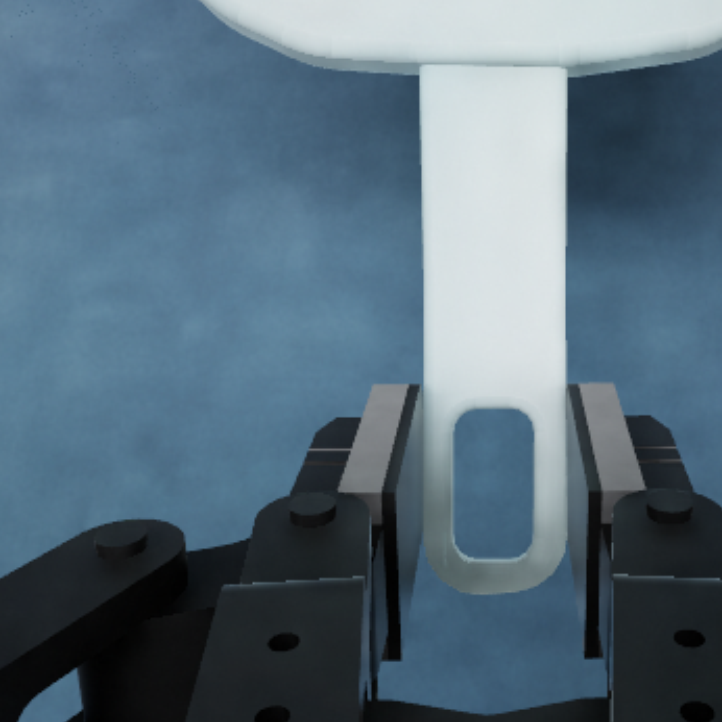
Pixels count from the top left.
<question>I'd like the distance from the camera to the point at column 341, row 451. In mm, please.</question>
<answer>145</answer>
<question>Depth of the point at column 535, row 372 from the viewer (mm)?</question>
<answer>157</answer>
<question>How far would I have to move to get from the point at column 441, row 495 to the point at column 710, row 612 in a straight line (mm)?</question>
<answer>72</answer>
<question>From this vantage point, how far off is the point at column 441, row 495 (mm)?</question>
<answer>157</answer>
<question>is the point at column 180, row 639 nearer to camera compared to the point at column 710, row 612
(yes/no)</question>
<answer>No.</answer>
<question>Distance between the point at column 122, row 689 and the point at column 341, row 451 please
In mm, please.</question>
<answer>43</answer>
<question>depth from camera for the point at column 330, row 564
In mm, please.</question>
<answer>109</answer>
